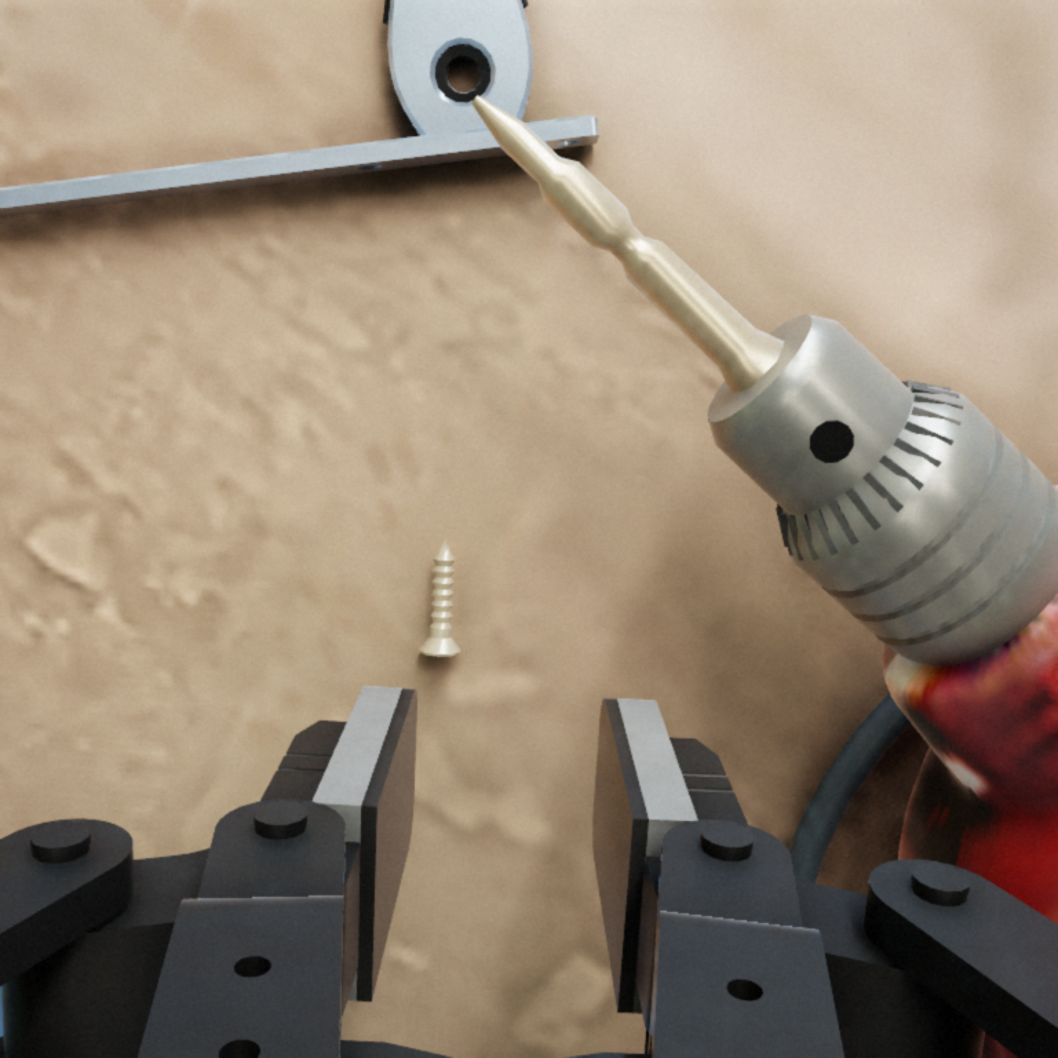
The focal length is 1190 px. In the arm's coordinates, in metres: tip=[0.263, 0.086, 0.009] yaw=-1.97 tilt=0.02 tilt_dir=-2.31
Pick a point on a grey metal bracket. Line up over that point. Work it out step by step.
Grey metal bracket: at (430, 51)
Spot straight below the gripper: (505, 647)
Gap right in the image ≈ -0.016 m
Gap up in the image ≈ 0.094 m
Image right, in the arm's axes = (cos(yaw), sin(yaw)) = (cos(-1.97), sin(-1.97)) = (-0.389, -0.921)
Image up, in the arm's axes = (-sin(yaw), cos(yaw)) = (0.921, -0.389)
Move = gap right * image right + gap up * image up = -0.016 * (-0.389, -0.921) + 0.094 * (0.921, -0.389) = (0.093, -0.022) m
Target = tip + move = (0.263, 0.086) + (0.093, -0.022) = (0.356, 0.064) m
Distance to move = sqrt(0.093^2 + (-0.022)^2) = 0.096 m
Already lined up (within 0.02 m)? 0.096 >= 0.02, so no
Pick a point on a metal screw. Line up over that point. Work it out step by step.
Metal screw: at (444, 573)
Spot straight below the gripper: (505, 647)
Gap right in the image ≈ -0.011 m
Gap up in the image ≈ 0.014 m
Image right, in the arm's axes = (cos(yaw), sin(yaw)) = (cos(-1.97), sin(-1.97)) = (-0.389, -0.921)
Image up, in the arm's axes = (-sin(yaw), cos(yaw)) = (0.921, -0.389)
Move = gap right * image right + gap up * image up = -0.011 * (-0.389, -0.921) + 0.014 * (0.921, -0.389) = (0.017, 0.005) m
Target = tip + move = (0.263, 0.086) + (0.017, 0.005) = (0.280, 0.091) m
Distance to move = sqrt(0.017^2 + 0.005^2) = 0.018 m
Already lined up (within 0.02 m)? 0.018 < 0.02, so yes
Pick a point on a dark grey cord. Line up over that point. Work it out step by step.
Dark grey cord: at (830, 801)
Spot straight below the gripper: (505, 647)
Gap right in the image ≈ 0.057 m
Gap up in the image ≈ -0.023 m
Image right, in the arm's axes = (cos(yaw), sin(yaw)) = (cos(-1.97), sin(-1.97)) = (-0.389, -0.921)
Image up, in the arm's axes = (-sin(yaw), cos(yaw)) = (0.921, -0.389)
Move = gap right * image right + gap up * image up = 0.057 * (-0.389, -0.921) + (-0.023) * (0.921, -0.389) = (-0.043, -0.044) m
Target = tip + move = (0.263, 0.086) + (-0.043, -0.044) = (0.220, 0.042) m
Distance to move = sqrt((-0.043)^2 + (-0.044)^2) = 0.062 m
Already lined up (within 0.02 m)? 0.062 >= 0.02, so no
